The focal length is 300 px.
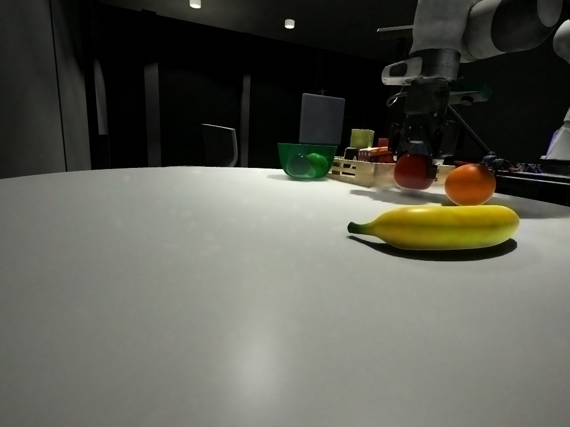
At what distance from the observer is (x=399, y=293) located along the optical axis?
0.596 ft

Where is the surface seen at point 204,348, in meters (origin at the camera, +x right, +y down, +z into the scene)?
(-0.033, 0.056, 0.124)

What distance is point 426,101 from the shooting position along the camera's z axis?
0.541 metres

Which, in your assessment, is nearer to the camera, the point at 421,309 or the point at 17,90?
the point at 421,309

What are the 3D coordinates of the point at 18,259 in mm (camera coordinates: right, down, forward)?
(-174, 30, 196)

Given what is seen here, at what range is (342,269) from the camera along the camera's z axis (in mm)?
213

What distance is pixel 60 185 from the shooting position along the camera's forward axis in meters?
0.466

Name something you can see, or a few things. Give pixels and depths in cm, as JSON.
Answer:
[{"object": "orange fruit", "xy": [458, 182], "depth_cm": 46.9}, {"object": "yellow banana", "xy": [422, 222], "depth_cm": 24.5}, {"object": "yellow green block", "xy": [362, 140], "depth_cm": 86.2}, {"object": "red fruit", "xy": [415, 178], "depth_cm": 56.9}]

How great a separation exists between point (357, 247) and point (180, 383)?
0.613 feet

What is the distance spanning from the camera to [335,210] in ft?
1.330

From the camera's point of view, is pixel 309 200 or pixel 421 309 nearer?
pixel 421 309

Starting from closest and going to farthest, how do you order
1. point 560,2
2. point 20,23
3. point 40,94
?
point 560,2 → point 20,23 → point 40,94

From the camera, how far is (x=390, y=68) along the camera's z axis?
1.812 feet

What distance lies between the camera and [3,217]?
287mm

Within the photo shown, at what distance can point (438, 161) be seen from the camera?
0.547 metres

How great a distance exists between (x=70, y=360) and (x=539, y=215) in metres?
0.588

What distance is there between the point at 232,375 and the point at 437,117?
1.880 feet

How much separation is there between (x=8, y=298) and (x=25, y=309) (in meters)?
0.019
